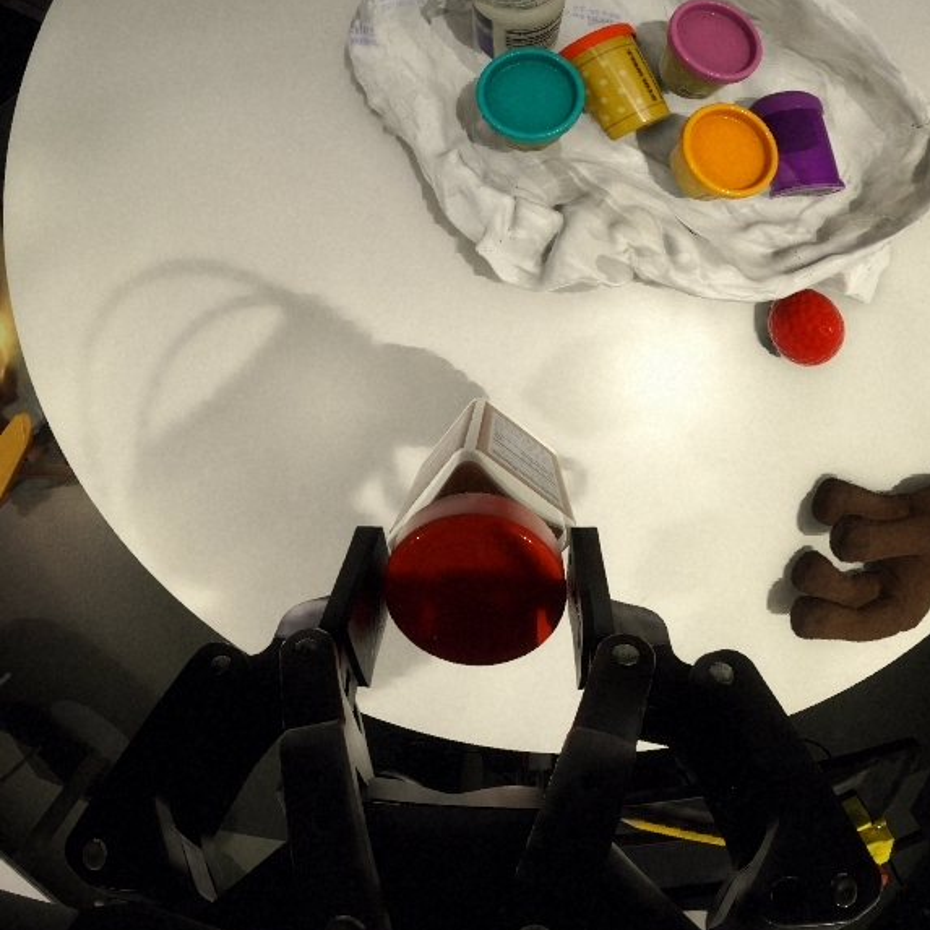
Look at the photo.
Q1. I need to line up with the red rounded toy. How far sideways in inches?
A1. 6.5 right

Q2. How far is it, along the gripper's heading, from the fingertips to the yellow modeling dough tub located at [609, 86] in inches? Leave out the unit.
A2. 7.1

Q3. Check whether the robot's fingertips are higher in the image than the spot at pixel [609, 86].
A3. no

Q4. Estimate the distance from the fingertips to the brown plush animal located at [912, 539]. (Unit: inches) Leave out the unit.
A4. 11.8

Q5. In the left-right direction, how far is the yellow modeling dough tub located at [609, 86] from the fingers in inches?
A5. 2.2 right

